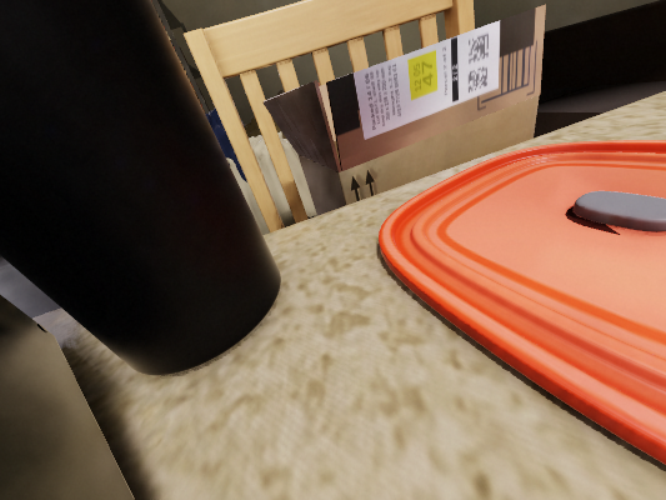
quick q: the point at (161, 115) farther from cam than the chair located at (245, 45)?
no

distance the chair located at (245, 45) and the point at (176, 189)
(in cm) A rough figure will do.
About 45 centimeters, straight-line.

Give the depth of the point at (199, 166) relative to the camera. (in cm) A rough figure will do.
Depth: 8 centimeters.

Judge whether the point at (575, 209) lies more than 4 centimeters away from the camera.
yes

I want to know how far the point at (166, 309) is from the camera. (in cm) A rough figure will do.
Somewhere near 8 centimeters.

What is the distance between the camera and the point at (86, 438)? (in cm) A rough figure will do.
It's 7 centimeters away.

